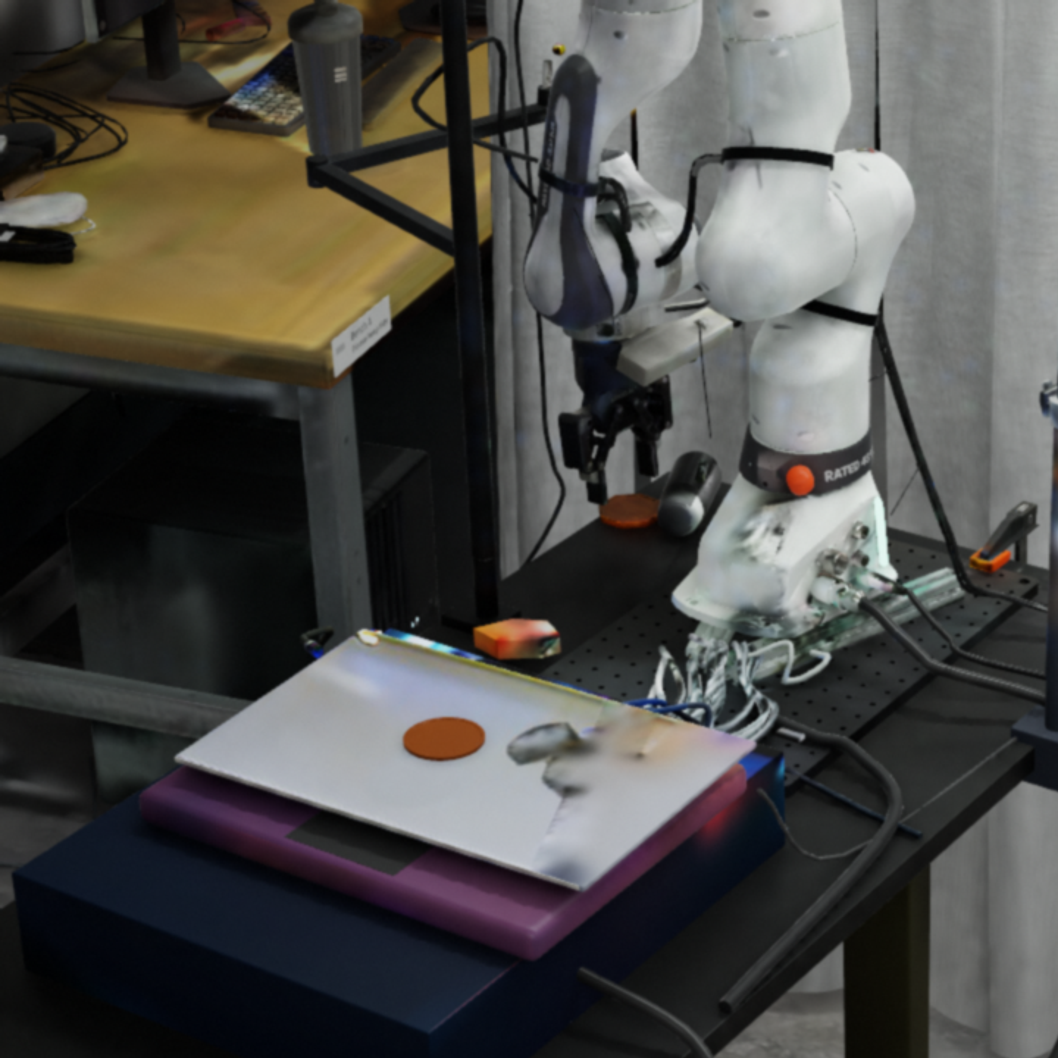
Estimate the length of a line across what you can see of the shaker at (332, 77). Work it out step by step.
Actual size ≈ 8.4 cm
Endpoints: (298, 77), (361, 77)
Size in the image = 361 − 298 = 63 px
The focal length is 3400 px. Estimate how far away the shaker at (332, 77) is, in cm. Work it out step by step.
Distance = focal length × actual size ÷ size in the image = 3400 × 8.4 ÷ 63 = 453.3 cm
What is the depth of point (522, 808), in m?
2.669
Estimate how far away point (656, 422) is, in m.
3.441
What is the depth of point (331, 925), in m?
2.617
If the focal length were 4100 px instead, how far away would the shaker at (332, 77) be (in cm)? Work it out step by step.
Distance = focal length × actual size ÷ size in the image = 4100 × 8.4 ÷ 63 = 546.7 cm
